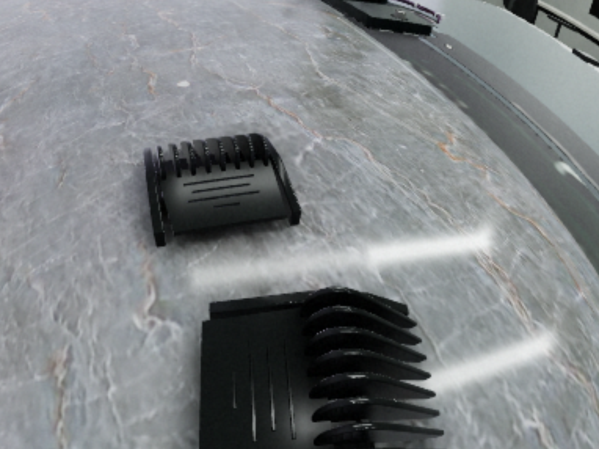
**the depth at the black comb attachment at pixel 323,349? Round it.**
About 8 cm.

**What distance is the spot at pixel 405,308 from the camera at? Round it.**
About 10 cm.

**Looking at this photo, what's the depth of the spot at pixel 141,237? Round it.**
About 11 cm.

**Which lies at a shorter distance from the camera: the spot at pixel 250,151 or the spot at pixel 273,105?**
The spot at pixel 250,151.

**Find the distance between the spot at pixel 326,142 and the camera. Round it.**
About 16 cm.

**Please report the distance between the lens and the spot at pixel 126,40. Round it.**
About 23 cm.

**What is the distance between the camera and the spot at pixel 377,226? Round it.**
About 13 cm.

**Kindly provide the distance between the black comb attachment at pixel 323,349 and the spot at pixel 141,237. Round it.**
About 6 cm.

